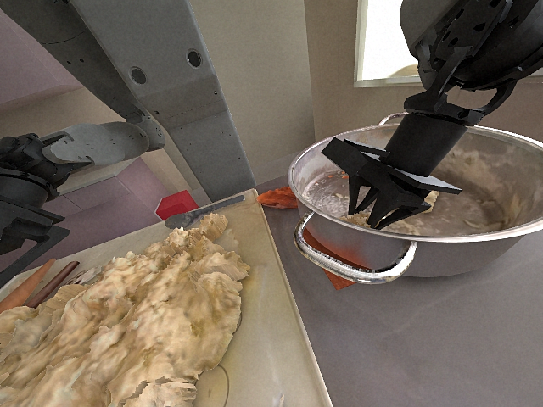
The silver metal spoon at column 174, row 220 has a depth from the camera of 42 centimetres.
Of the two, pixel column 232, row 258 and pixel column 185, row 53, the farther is pixel column 185, row 53.
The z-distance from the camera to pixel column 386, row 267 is 13 centimetres.
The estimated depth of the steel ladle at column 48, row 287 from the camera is 35 centimetres.
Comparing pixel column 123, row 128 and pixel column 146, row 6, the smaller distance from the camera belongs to pixel column 146, row 6.
